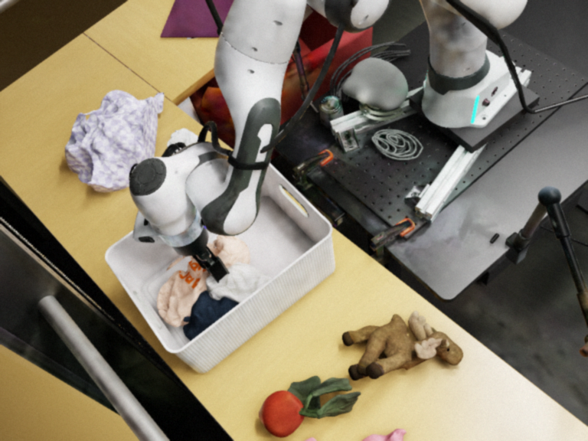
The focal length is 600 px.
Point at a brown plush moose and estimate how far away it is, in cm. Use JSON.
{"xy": [403, 355], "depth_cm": 111.2}
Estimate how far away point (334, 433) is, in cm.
111.7
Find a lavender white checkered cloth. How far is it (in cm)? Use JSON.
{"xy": [103, 149], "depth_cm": 144.3}
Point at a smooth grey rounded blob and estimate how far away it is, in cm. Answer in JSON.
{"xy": [387, 80], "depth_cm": 140.0}
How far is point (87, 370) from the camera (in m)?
1.071
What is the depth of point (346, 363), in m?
1.182
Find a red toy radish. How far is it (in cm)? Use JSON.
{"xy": [289, 403], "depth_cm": 109.0}
